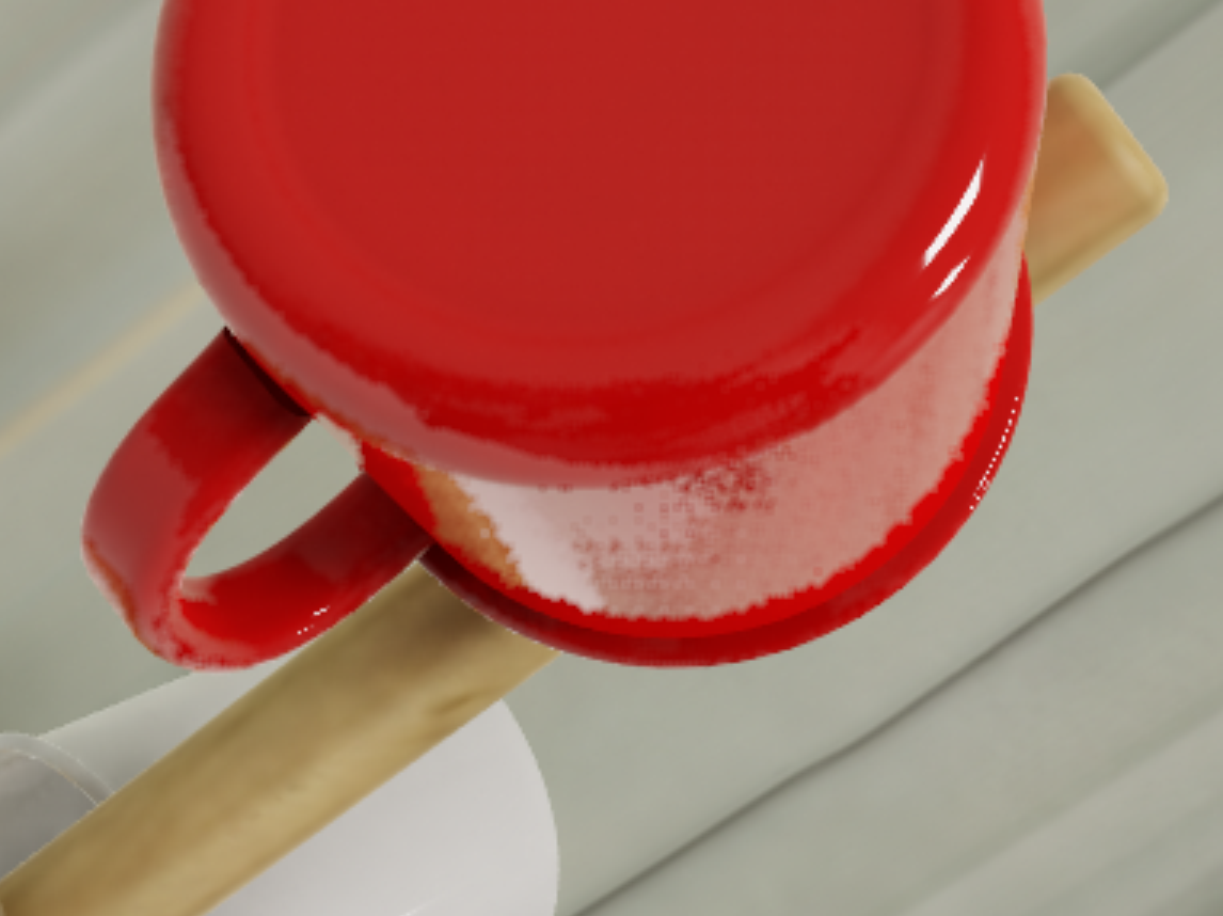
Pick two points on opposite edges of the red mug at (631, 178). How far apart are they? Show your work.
True span ≈ 6.3 cm
Opposite edges: (154, 153), (1030, 200)
Span in pixels = √((1030 - 154)² + (200 - 153)²) = 877 px
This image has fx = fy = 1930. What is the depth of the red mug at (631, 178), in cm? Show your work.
Depth = focal length · true span / span in pixels = 1930 · 6.3 / 877 = 13.9 cm
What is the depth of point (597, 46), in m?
0.140
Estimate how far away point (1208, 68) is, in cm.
38.9
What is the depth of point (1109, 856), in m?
0.536
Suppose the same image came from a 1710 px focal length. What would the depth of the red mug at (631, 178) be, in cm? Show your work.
Depth = focal length · true span / span in pixels = 1710 · 6.3 / 877 = 12.3 cm
